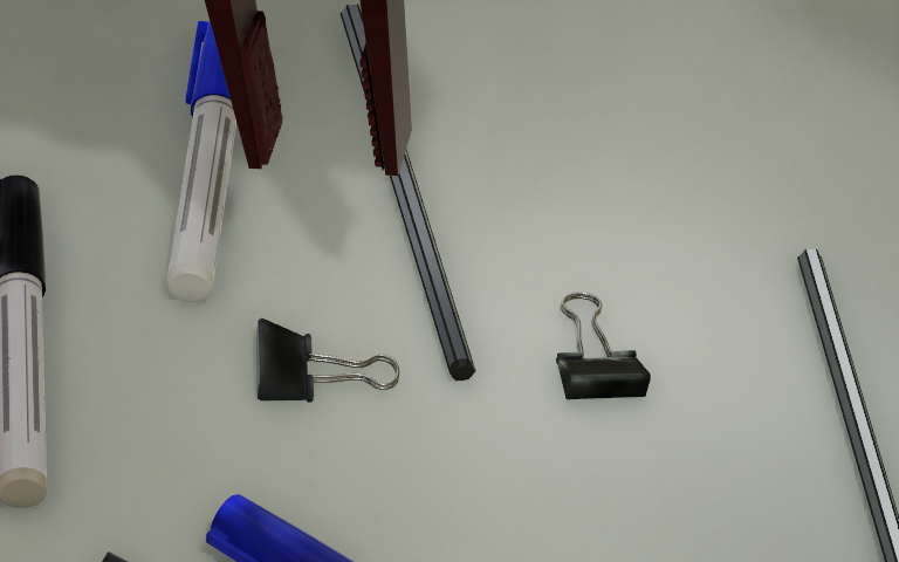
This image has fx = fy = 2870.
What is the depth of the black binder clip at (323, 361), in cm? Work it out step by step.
True span: about 4.7 cm
Opposite edges: (256, 359), (399, 365)
Span in the image = sqrt((399 - 256)^2 + (365 - 359)^2) = 143 px
Depth = focal length * true span / span in the image = 2870 * 4.7 / 143 = 94.3 cm
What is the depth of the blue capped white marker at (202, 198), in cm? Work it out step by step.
True span: about 1.4 cm
Opposite edges: (180, 195), (224, 201)
Span in the image = sqrt((224 - 180)^2 + (201 - 195)^2) = 44 px
Depth = focal length * true span / span in the image = 2870 * 1.4 / 44 = 91.3 cm
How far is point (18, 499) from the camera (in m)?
0.846
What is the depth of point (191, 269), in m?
0.908
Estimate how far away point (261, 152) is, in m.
0.860
